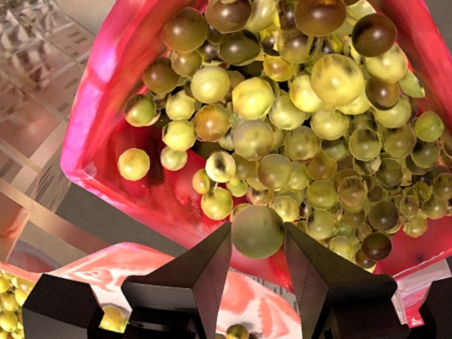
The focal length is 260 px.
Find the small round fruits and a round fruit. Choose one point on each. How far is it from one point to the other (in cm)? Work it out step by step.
Small round fruits: at (336, 123), depth: about 19.6 cm
Round fruit: at (253, 237), depth: about 13.0 cm
Offset in the image plane: about 10.1 cm
Depth offset = 19.6 - 13.0 = 6.6 cm
Straight-line distance = sqrt(offset in the image plane^2 + depth offset^2) = sqrt(10.1^2 + 6.6^2) = 12.1 cm
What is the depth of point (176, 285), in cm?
7.9
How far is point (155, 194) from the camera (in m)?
0.21
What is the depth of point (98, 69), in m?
0.12
